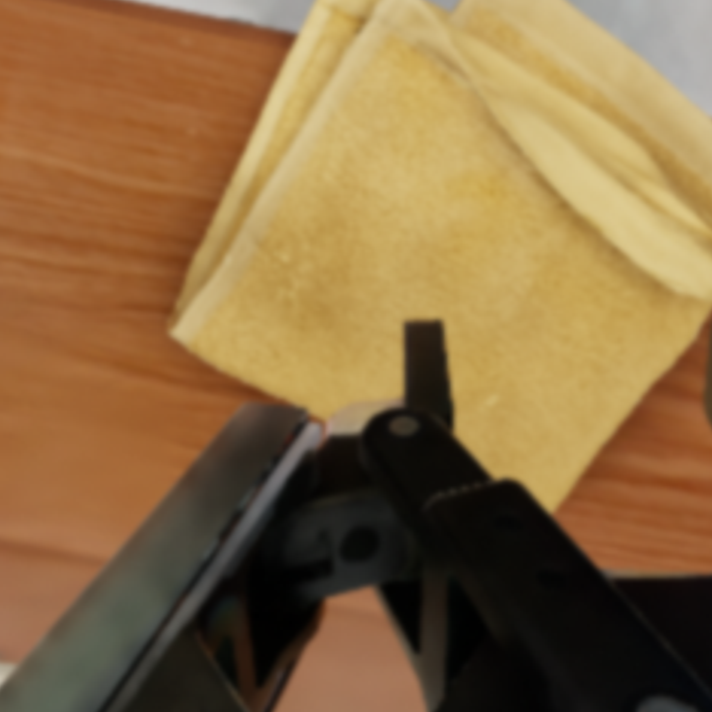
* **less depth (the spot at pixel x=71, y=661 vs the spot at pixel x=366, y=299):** the spot at pixel x=71, y=661
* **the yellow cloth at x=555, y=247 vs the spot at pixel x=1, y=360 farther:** the spot at pixel x=1, y=360
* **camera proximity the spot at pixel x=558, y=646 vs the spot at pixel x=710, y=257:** the spot at pixel x=558, y=646
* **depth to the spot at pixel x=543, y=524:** 4 inches
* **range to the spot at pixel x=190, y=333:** 13 inches
